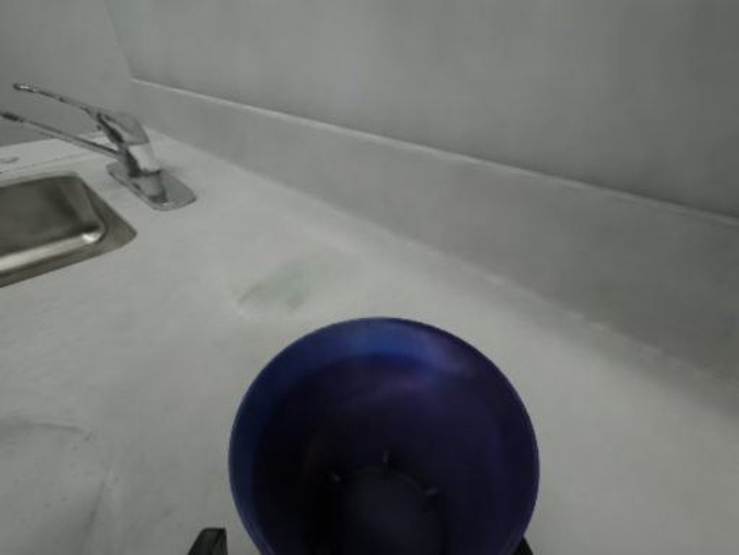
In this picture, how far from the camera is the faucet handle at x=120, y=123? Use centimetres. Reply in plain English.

The picture puts the faucet handle at x=120, y=123 at a depth of 47.7 centimeters.

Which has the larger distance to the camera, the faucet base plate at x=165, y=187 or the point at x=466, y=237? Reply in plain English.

Between the point at x=466, y=237 and the faucet base plate at x=165, y=187, the one that lies farther from the camera is the faucet base plate at x=165, y=187.

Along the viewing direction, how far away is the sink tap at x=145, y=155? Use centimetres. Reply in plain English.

Relative to the camera, the sink tap at x=145, y=155 sits at a depth of 51.3 centimeters.

